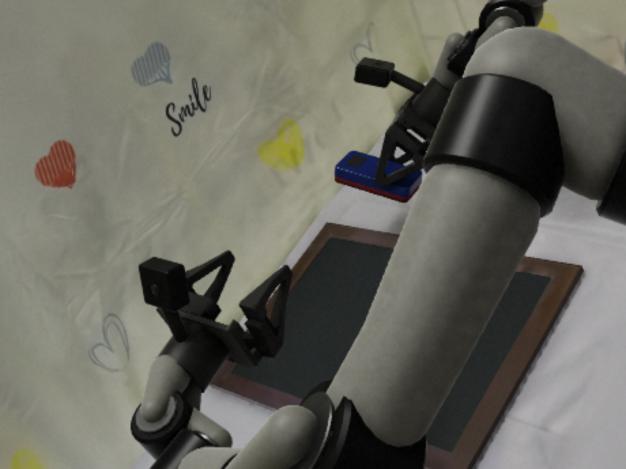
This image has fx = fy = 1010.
[INFO] the spot at pixel 315,230 camera depth: 145 centimetres.
[INFO] spatial distance the spot at pixel 531,283 to the spot at pixel 46,230: 60 centimetres.
[INFO] more remote of the spot at pixel 481,441 and the spot at pixel 221,101: The spot at pixel 221,101.
[INFO] the spot at pixel 623,432/the spot at pixel 531,283 farther from lens: The spot at pixel 531,283.
[INFO] the spot at pixel 388,99 range from camera: 157 centimetres.
[INFO] depth of the spot at pixel 46,230: 125 centimetres.
